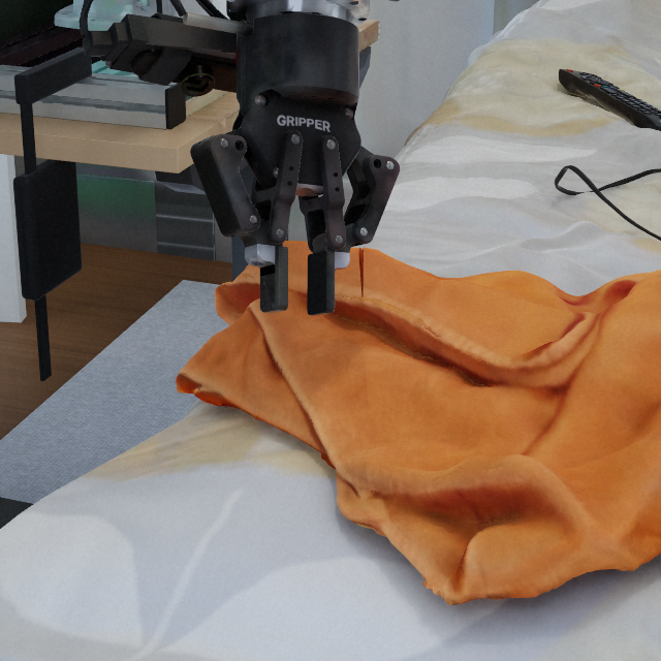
camera range to the spot at [123, 344] (centimetres) ... 286.3
the spot at [248, 620] depth (from camera) (centimetres) ... 87.0
the spot at [248, 620] to the spot at [33, 450] dist (centimetres) ... 165.4
the spot at [609, 52] range from camera (centimetres) ... 197.3
